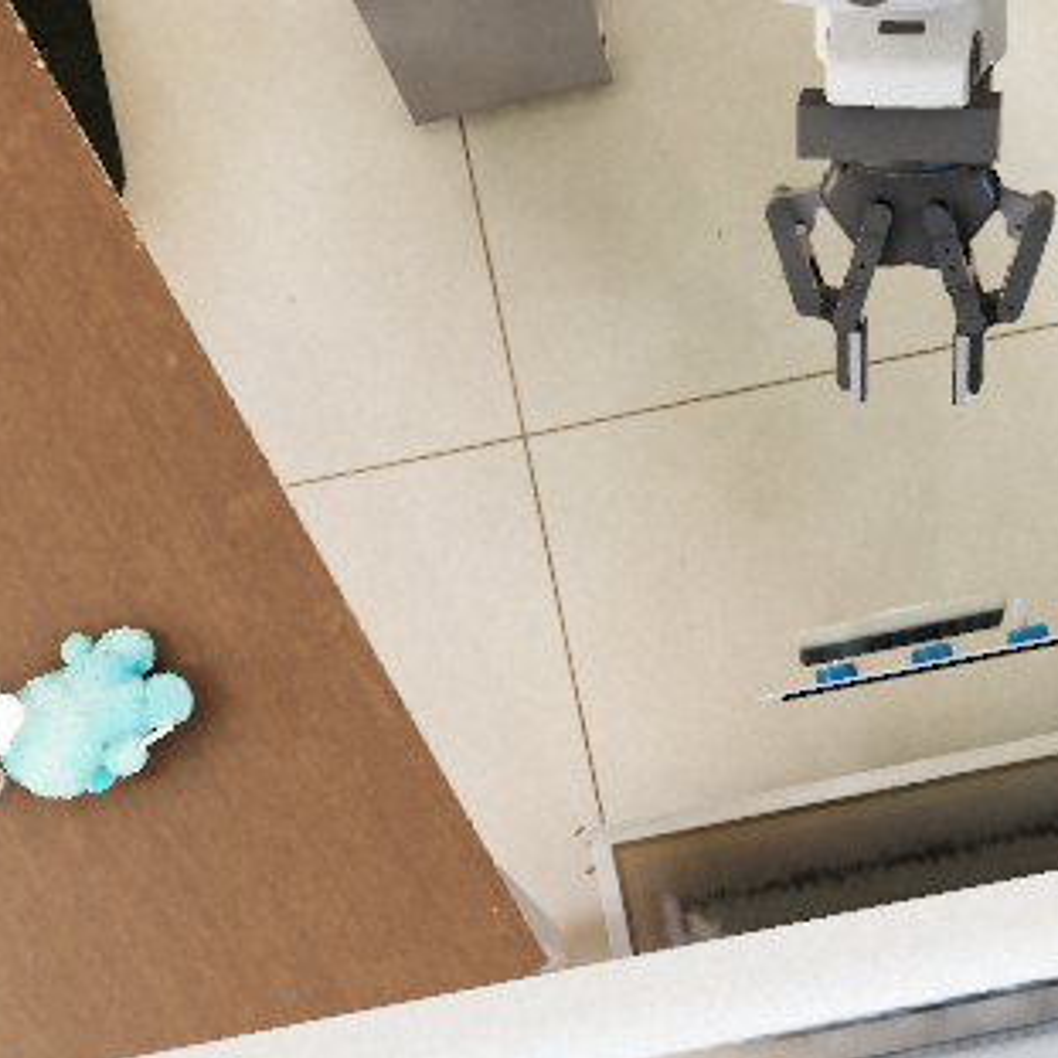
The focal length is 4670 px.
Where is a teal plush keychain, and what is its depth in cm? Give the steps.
Position in the image: (45, 726)
Edges: (27, 684), (86, 788)
Size in the image = sqrt((86 - 27)^2 + (788 - 684)^2) = 120 px
Physical size: about 6.3 cm
Distance = focal length * physical size / size in the image = 4670 * 6.3 / 120 = 245.2 cm
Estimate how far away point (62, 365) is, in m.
2.482
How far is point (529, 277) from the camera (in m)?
3.215
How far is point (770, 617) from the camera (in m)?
3.176
